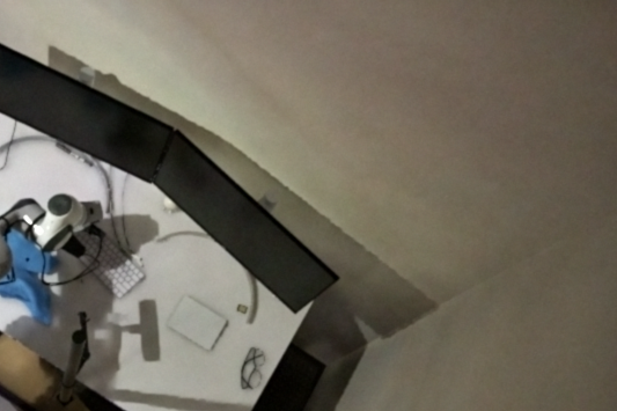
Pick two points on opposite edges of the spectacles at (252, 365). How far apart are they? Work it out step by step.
Real size: about 12.6 cm
Endpoints: (248, 386), (256, 348)
Size in pixels = sqrt((256 - 248)^2 + (386 - 348)^2) = 39 px
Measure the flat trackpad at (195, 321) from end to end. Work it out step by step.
Real size: about 15.8 cm
Endpoints: (176, 310), (217, 335)
Size in pixels = sqrt((217 - 176)^2 + (335 - 310)^2) = 48 px
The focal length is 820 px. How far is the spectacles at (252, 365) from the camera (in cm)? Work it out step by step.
Distance = focal length * real size / size in pixels = 820 * 12.6 / 39 = 264.9 cm
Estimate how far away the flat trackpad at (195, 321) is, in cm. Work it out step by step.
Distance = focal length * real size / size in pixels = 820 * 15.8 / 48 = 269.9 cm
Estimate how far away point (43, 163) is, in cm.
271.3
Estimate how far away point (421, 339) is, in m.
2.60
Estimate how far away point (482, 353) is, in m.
2.07
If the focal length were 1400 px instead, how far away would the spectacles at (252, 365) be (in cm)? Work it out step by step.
Distance = focal length * real size / size in pixels = 1400 * 12.6 / 39 = 452.3 cm
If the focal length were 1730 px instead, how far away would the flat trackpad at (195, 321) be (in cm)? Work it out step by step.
Distance = focal length * real size / size in pixels = 1730 * 15.8 / 48 = 569.5 cm
